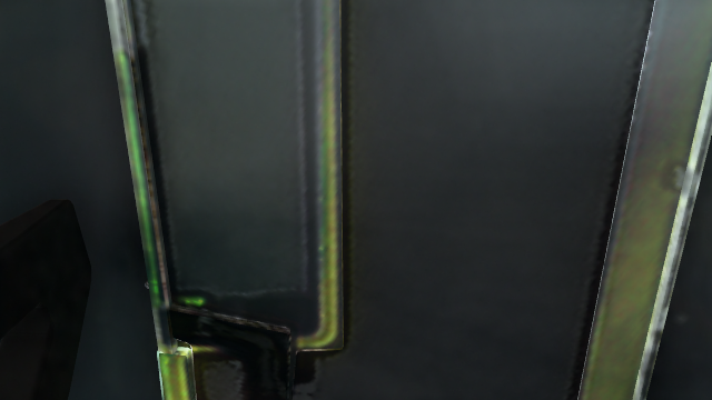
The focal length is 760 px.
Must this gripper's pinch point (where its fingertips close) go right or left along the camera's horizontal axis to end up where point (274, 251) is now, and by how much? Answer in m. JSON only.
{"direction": "left", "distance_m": 0.023}

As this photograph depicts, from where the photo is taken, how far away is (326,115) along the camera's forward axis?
0.097m

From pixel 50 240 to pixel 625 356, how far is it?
8.5cm

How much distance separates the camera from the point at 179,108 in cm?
9.7

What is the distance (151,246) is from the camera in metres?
0.105

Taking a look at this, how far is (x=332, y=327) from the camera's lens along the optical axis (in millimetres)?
113

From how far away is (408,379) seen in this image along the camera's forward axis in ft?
0.387

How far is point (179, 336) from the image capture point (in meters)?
0.112

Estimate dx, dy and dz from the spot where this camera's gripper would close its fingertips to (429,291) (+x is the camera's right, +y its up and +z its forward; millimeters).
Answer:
(-1, -8, 4)

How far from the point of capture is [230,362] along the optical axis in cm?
11.5

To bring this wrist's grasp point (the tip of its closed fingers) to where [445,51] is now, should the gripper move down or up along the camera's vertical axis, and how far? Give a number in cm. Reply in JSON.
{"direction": "up", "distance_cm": 2.3}

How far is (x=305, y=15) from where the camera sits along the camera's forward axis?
91 millimetres

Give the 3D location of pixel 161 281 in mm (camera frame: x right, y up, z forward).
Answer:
(-27, -12, 107)

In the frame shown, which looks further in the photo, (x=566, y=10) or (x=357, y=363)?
(x=357, y=363)

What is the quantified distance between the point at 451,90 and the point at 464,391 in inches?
1.98

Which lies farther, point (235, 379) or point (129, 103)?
point (235, 379)

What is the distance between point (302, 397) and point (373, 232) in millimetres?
32

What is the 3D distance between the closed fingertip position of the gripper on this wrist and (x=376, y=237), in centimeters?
0.9

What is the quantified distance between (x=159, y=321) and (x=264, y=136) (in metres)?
0.033

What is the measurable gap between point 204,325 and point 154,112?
0.109ft

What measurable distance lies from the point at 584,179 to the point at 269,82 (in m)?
0.044

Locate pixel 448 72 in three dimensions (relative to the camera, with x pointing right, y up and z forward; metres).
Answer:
(0.012, 0.016, 0.095)

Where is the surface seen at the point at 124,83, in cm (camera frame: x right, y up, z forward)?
(-2.9, 1.4, 9.4)

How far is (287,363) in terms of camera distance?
11.5 cm
